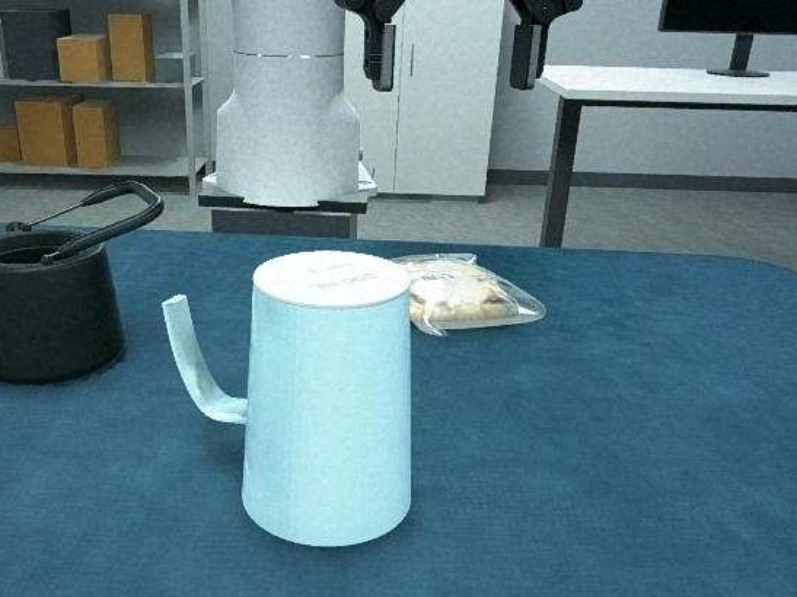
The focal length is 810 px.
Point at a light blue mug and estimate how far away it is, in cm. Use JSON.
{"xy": [354, 321], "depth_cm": 30.1}
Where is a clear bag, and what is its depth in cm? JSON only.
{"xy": [456, 294], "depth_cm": 54.6}
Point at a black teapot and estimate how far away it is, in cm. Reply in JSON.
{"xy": [47, 299], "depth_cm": 44.2}
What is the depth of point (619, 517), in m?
0.36
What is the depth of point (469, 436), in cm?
41.9
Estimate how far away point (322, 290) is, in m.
0.31
